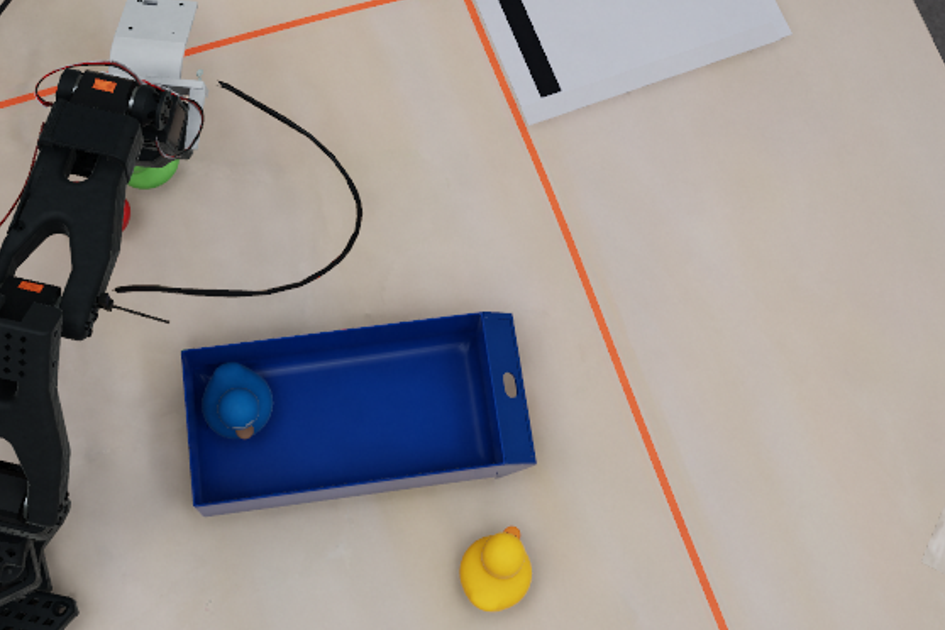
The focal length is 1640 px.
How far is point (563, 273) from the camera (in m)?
1.128
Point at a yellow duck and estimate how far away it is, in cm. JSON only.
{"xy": [485, 573], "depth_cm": 102.4}
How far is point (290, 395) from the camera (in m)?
1.082
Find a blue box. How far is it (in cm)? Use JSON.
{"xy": [447, 385], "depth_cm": 109.0}
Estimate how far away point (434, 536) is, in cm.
105.4
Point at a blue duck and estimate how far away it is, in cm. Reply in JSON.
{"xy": [244, 402], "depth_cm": 103.6}
